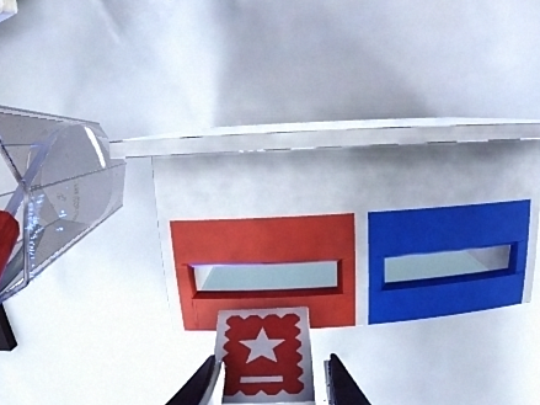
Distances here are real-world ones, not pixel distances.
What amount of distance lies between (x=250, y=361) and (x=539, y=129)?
0.306ft

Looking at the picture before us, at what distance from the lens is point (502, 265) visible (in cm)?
14.3

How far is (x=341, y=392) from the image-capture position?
0.279 ft

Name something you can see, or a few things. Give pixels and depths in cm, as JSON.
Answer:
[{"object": "red stamp tile", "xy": [257, 348], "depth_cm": 10.9}, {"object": "box", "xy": [401, 213], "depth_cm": 12.3}]

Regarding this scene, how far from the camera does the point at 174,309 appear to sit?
133 millimetres

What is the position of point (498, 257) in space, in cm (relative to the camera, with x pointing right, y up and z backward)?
(8.8, -2.3, -14.6)

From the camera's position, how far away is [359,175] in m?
0.122

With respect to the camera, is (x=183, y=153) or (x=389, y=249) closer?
(x=183, y=153)

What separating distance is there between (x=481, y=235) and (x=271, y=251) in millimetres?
67

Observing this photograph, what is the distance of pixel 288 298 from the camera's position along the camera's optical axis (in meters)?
0.130

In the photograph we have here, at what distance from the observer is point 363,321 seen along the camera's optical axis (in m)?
0.131

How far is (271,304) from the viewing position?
13.1 cm

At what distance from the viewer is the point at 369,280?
0.420 ft

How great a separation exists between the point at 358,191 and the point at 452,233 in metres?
0.033

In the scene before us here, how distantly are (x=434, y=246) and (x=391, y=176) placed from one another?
1.06 inches

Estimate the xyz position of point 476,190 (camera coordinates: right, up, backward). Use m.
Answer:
(0.064, 0.003, -0.120)
